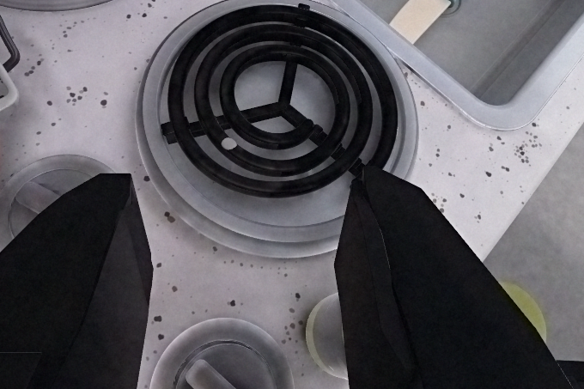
Prompt: depth from camera for the toy knife at (420, 4)
Answer in mm. Format: JSON
Response: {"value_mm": 337}

Prompt: how far do the fingers have to go forward to get to pixel (49, 130)
Answer in mm. Format: JSON
Response: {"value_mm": 107}

Prompt: fingertips to pixel (215, 7) under 90 millimeters? Format: JSON
Response: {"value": false}

Prompt: Tell me the sideways distance I'd have to cover to line up with the toy knife at (420, 4). Answer in mm. Format: JSON Count left as positive.
Response: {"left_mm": -117}

Prompt: Pixel (49, 130), left of the hand or right of it? Format: JSON
Response: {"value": "left"}

